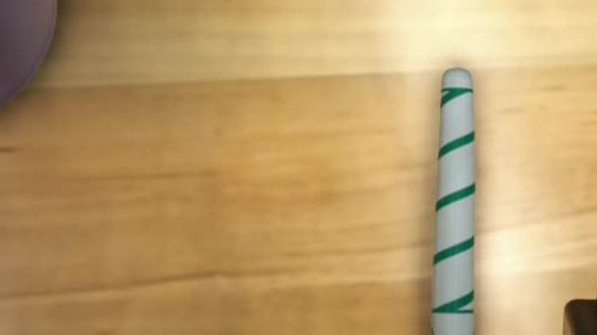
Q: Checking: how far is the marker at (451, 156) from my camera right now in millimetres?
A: It's 250 millimetres away.
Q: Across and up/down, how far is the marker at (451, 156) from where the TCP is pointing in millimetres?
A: 28 millimetres to the left and 9 millimetres up.
